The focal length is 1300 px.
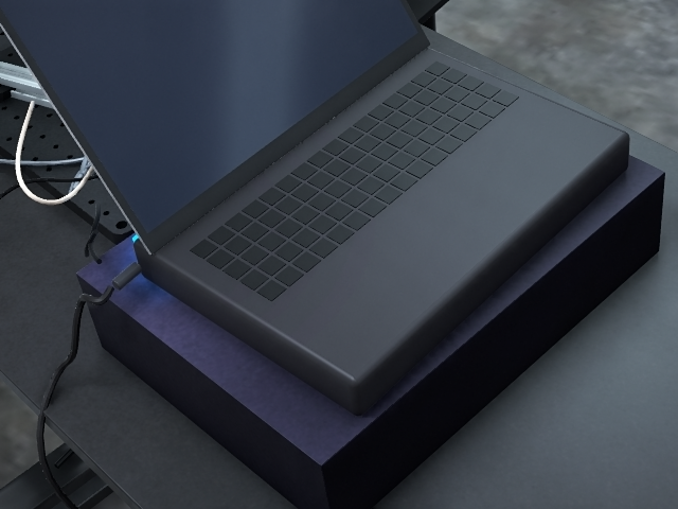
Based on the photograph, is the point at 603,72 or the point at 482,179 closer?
the point at 482,179

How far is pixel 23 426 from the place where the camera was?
7.003 feet

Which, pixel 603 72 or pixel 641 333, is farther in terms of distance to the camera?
pixel 603 72

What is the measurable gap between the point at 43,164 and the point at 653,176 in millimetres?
602

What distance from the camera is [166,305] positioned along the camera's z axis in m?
1.04

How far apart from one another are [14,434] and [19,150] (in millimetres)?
1247

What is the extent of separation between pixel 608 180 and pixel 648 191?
0.04 meters

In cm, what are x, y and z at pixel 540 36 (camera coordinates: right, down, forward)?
(43.2, -46.6, 278.0)

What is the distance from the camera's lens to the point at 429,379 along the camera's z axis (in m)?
0.96

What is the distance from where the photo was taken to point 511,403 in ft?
3.43

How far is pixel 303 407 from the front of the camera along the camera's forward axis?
0.94 m

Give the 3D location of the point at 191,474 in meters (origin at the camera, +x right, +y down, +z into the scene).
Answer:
(-0.117, 0.174, 1.030)

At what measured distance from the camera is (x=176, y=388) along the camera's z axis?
41.34 inches

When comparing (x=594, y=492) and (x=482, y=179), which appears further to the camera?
(x=482, y=179)

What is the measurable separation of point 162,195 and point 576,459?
0.38m

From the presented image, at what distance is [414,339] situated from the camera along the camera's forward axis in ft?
3.08

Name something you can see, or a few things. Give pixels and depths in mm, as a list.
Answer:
- laptop (185, 113): 1042 mm

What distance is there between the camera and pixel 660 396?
1033 mm
